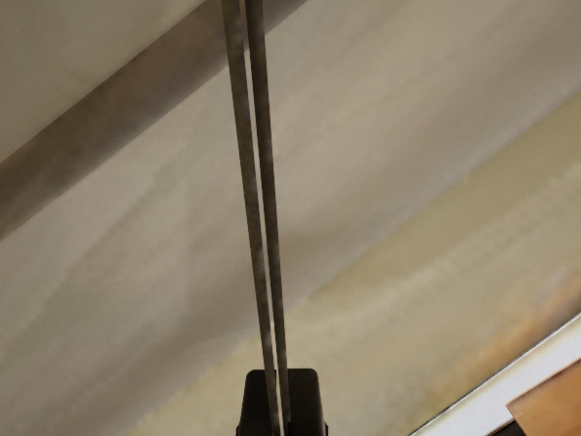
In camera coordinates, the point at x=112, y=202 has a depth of 8 inches.
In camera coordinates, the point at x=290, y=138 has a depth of 9 inches.
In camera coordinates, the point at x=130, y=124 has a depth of 7 inches.
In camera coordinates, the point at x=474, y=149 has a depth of 13 inches.
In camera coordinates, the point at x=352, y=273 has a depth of 14 inches.
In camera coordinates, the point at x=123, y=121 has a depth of 7 inches.
